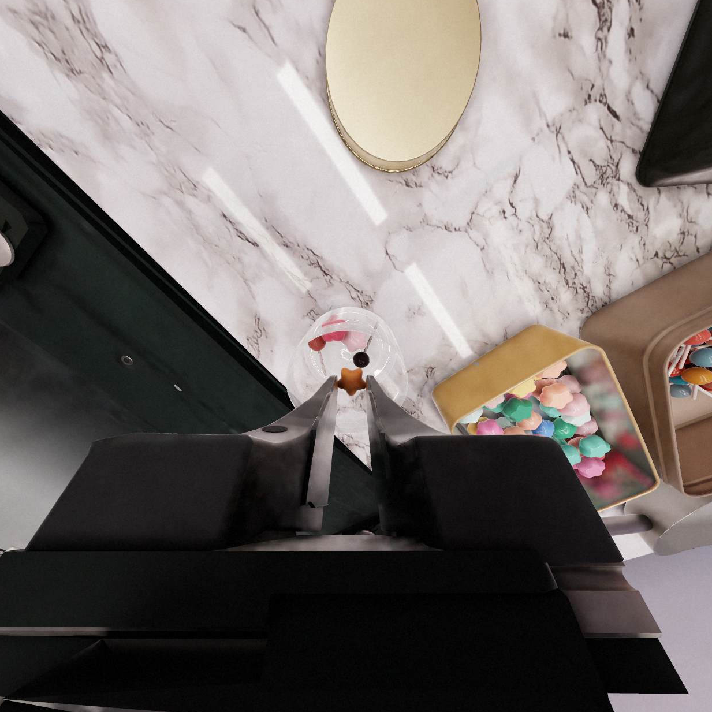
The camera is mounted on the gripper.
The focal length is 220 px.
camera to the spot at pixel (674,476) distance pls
About 0.179 metres.

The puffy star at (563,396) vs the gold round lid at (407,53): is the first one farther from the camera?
Yes.

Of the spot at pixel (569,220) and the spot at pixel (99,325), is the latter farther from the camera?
Yes.

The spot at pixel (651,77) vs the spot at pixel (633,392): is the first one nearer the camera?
Yes.

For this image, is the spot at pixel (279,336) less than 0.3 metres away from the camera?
Yes.

